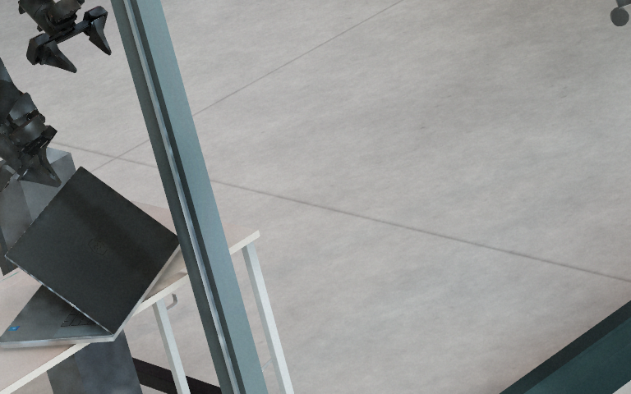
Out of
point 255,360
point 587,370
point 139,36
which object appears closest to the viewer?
point 139,36

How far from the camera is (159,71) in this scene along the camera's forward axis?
4.196 m

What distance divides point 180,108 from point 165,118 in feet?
0.106

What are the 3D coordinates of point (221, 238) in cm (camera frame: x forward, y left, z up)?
(435.5, 17.5, -7.7)

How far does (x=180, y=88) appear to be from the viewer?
423.3 cm

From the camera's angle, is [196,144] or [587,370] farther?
[587,370]

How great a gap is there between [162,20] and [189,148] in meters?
0.249

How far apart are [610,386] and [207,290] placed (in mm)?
1196

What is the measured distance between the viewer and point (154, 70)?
4194 mm

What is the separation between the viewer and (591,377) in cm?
513.8

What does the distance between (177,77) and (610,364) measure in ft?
4.709

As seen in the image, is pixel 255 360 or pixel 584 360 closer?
pixel 255 360

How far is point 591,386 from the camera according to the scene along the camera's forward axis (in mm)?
5143

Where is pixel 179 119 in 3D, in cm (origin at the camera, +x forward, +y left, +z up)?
(424.4, 24.7, 14.1)

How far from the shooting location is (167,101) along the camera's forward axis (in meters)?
4.218

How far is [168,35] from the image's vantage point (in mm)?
4197

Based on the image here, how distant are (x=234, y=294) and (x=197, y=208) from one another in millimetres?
199

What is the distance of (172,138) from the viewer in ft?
13.946

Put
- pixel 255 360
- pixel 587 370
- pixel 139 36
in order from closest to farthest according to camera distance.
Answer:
pixel 139 36 < pixel 255 360 < pixel 587 370

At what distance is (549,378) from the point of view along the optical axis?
16.656 ft

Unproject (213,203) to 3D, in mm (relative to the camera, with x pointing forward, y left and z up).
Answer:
(4328, 189, -11)

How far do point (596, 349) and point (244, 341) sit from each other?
1048 millimetres

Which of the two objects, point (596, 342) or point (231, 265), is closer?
point (231, 265)
